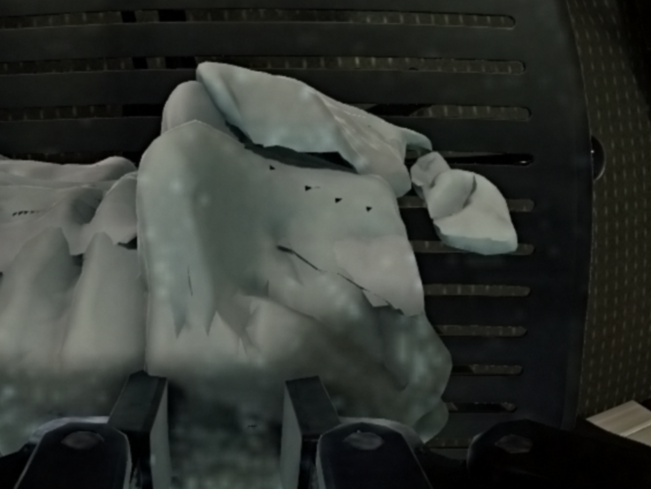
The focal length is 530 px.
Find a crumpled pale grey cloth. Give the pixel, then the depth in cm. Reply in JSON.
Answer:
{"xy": [29, 306], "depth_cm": 8.9}

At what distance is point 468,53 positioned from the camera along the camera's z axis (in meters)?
0.273

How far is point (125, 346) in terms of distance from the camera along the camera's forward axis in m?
0.090

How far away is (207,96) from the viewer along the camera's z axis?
0.318 ft

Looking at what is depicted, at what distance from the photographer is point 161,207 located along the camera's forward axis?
0.273 ft

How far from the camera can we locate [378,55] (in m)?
0.274

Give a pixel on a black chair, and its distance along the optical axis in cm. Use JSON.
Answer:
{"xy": [554, 173], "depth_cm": 28.1}

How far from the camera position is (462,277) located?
0.304 m

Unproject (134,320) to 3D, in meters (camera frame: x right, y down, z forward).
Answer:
(-0.035, 0.015, 0.094)

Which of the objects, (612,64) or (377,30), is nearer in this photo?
(377,30)

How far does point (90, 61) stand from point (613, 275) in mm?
926

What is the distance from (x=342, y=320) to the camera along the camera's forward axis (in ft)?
0.365

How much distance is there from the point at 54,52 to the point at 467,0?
0.751 feet

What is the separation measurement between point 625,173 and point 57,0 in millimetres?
910

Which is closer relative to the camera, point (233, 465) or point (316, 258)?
point (233, 465)

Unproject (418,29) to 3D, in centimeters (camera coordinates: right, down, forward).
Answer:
(5.4, -11.4, 27.0)

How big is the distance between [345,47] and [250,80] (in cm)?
18.6

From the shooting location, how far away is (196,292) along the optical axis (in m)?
0.088

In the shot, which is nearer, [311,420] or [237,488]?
[311,420]
